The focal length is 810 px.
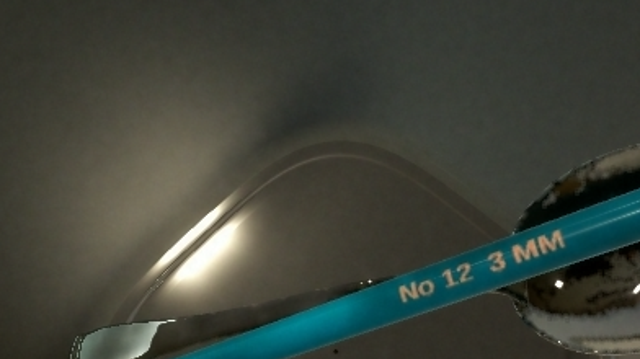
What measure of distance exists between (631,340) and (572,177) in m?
0.031

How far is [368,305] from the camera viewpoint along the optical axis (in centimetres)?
14.2

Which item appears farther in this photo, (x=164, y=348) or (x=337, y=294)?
(x=164, y=348)

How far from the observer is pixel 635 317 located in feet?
0.443

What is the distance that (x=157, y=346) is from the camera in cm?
18.0

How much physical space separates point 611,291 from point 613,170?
0.070 feet

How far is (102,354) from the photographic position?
0.625ft

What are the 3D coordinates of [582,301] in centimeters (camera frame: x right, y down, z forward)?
(4.6, 2.1, 14.3)

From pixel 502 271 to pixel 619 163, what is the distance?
33 millimetres

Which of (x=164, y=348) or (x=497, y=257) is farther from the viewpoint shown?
(x=164, y=348)

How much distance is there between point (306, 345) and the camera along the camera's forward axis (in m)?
0.151

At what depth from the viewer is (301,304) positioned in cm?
16.2

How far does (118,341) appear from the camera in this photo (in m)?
0.188

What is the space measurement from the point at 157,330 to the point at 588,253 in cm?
9.9

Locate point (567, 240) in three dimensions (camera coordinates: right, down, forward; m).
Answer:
(0.037, 0.009, 0.122)

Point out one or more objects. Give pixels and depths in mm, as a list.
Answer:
- blue coloured pencil (536,253): 125 mm

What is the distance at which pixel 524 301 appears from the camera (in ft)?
0.475
